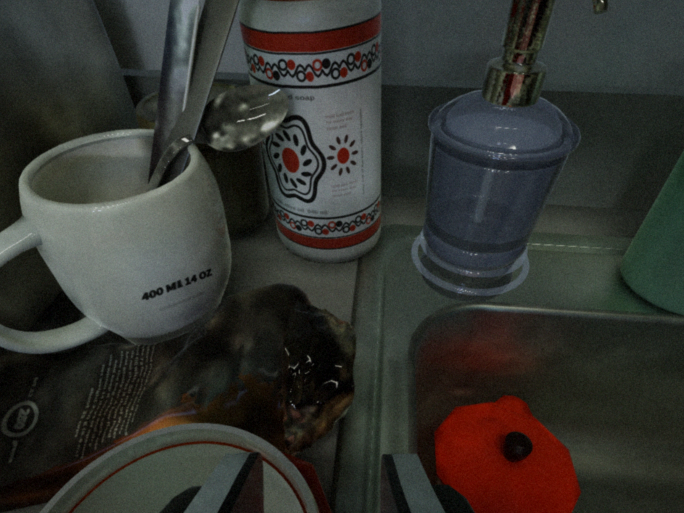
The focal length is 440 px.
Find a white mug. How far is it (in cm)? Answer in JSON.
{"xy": [151, 245], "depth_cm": 21.6}
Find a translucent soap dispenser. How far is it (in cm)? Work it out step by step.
Pixel: (483, 151)
Edge pixels: (444, 103), (570, 152)
Size in pixels = √((570 − 444)² + (152 − 103)²) = 135 px
Actual size ≈ 7.8 cm
Depth = focal length × actual size ÷ size in pixels = 440 × 7.8 ÷ 135 = 25.4 cm
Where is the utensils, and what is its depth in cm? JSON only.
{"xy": [230, 113], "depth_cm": 25.3}
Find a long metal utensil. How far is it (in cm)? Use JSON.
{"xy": [212, 30], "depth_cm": 22.7}
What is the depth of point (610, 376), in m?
0.360
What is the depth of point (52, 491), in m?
0.213
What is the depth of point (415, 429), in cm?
25.0
